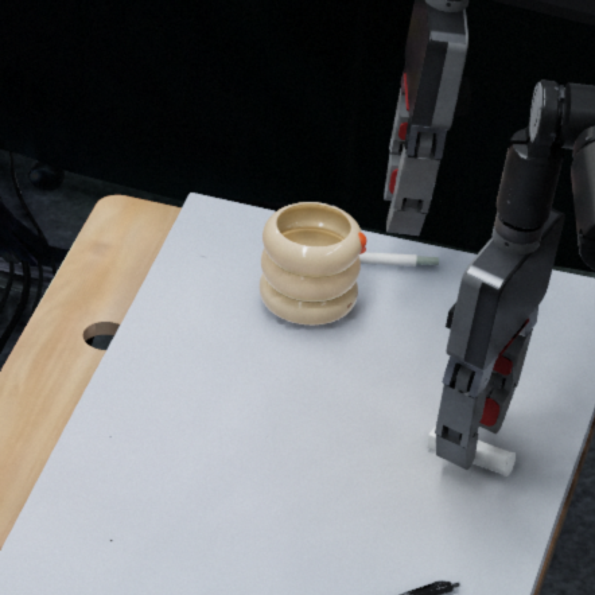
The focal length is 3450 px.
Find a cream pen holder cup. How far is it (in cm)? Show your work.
Location: (308, 283)
Opposite edges: (309, 324), (317, 202)
Apparent span = sqrt((317 - 309)**2 + (324 - 202)**2) = 122 px
Actual span ~ 12.9 cm
Distance = focal length * actual span / apparent span = 3450 * 12.9 / 122 = 364.8 cm
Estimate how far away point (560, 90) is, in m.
3.141
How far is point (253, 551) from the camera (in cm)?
331.8
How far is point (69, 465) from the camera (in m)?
3.387
